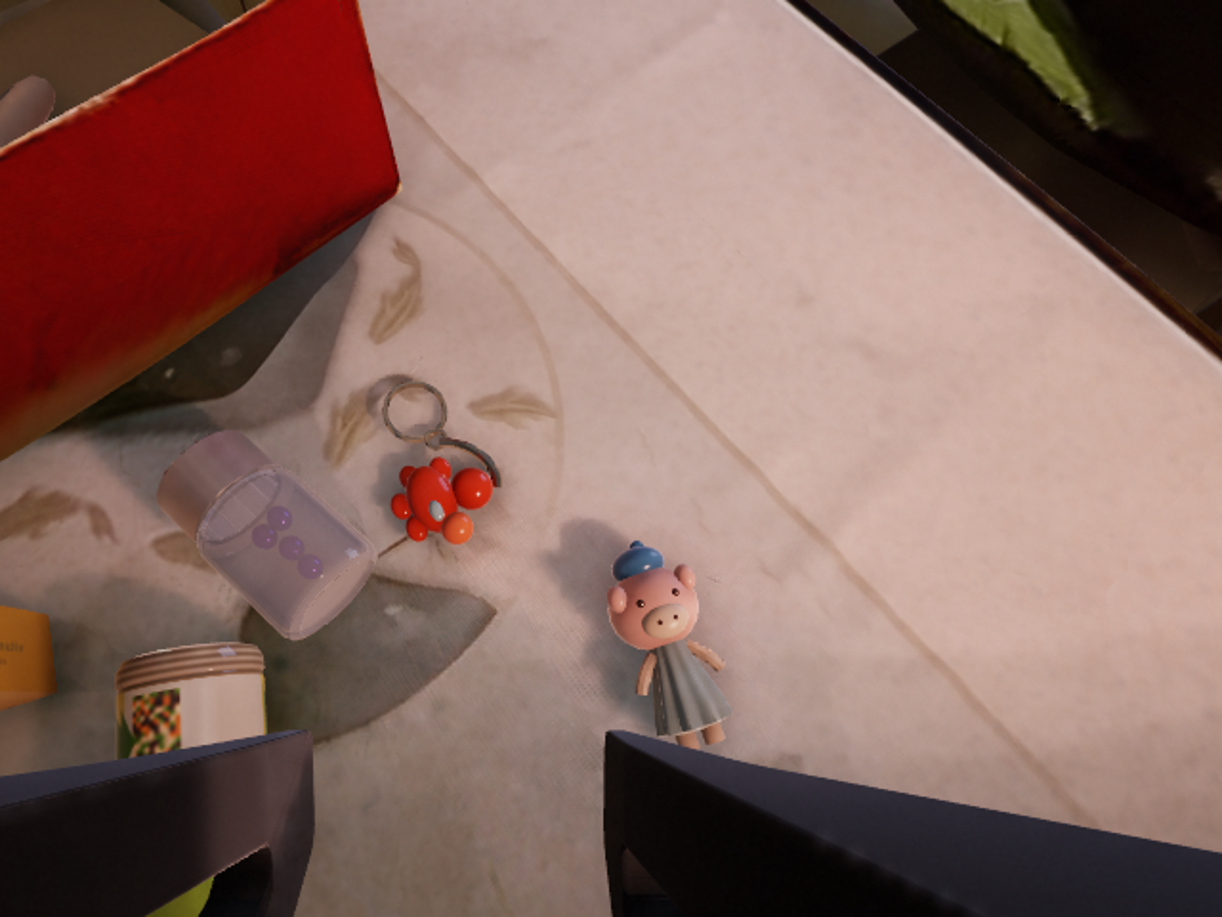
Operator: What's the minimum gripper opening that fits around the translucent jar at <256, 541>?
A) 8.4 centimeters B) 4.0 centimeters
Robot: B
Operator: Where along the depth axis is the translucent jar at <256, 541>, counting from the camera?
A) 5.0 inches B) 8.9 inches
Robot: B
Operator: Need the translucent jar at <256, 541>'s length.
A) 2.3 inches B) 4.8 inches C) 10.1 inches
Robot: A
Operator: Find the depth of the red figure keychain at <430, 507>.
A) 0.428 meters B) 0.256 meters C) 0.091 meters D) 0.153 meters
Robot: B
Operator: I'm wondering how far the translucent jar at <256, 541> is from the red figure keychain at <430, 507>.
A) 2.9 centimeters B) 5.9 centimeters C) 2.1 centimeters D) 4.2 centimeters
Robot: B
